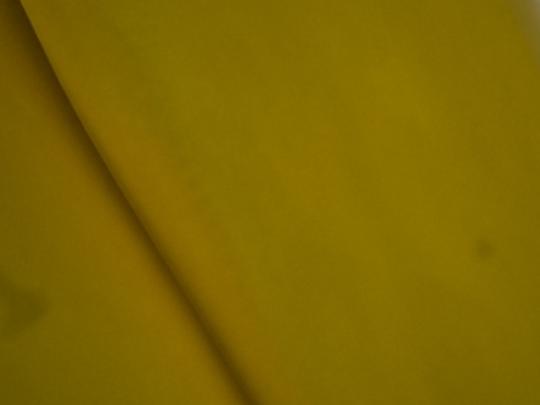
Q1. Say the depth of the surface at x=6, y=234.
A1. I'd estimate 63 mm.

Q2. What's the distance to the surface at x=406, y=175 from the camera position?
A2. The surface at x=406, y=175 sits about 60 mm away.

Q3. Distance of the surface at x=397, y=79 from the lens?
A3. 60 mm from the camera.

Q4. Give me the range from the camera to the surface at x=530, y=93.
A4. It's about 64 mm away.

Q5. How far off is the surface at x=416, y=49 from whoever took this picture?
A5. It's about 61 mm away.

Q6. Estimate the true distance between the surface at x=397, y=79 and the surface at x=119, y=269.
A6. My estimate is 23 mm.

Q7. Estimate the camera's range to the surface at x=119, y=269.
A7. About 65 mm.

